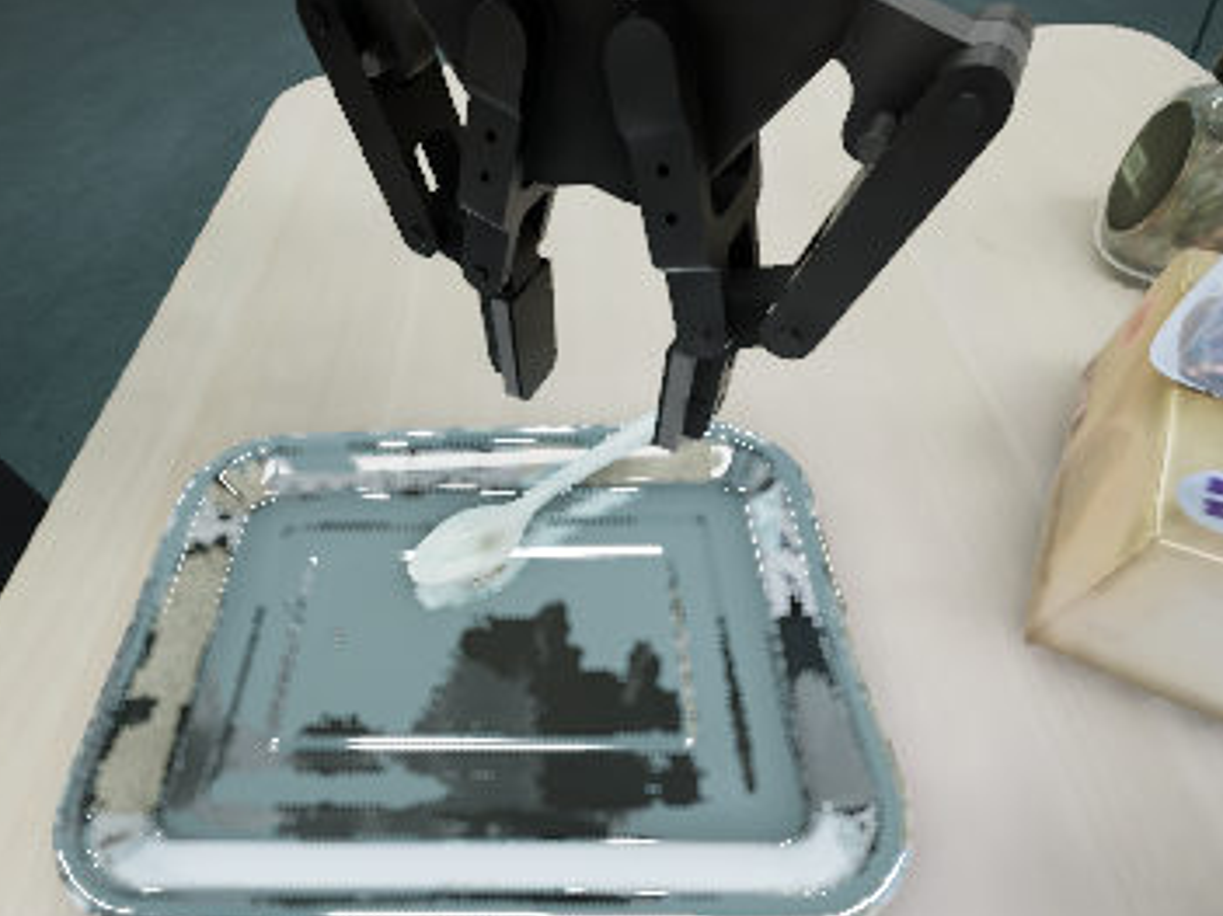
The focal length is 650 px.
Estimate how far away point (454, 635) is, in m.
0.25
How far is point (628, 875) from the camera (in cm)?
18.5
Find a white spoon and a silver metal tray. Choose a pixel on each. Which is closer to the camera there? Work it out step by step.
White spoon: at (454, 548), depth: about 26.6 cm
Silver metal tray: at (496, 722), depth: about 22.5 cm
Comparison: 22.5 < 26.6
Closer: silver metal tray
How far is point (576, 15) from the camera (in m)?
0.11
